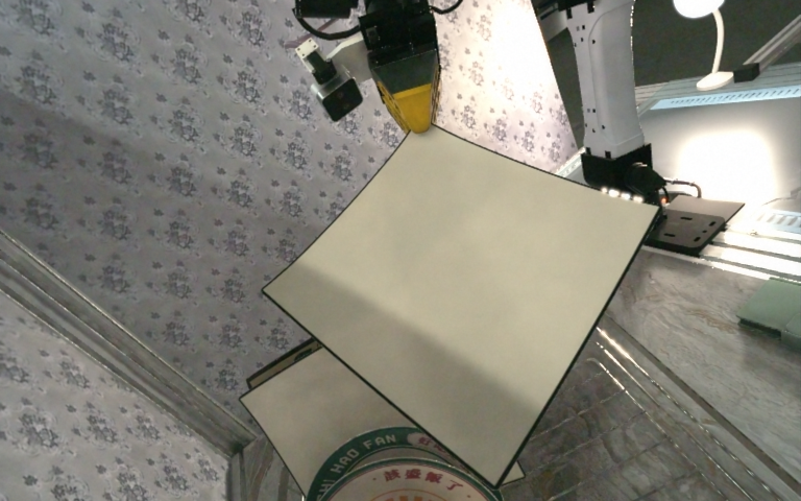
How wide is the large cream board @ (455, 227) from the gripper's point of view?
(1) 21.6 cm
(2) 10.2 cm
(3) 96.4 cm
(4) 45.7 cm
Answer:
1
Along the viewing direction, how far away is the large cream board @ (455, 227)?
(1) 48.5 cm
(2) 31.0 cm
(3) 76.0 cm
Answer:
2
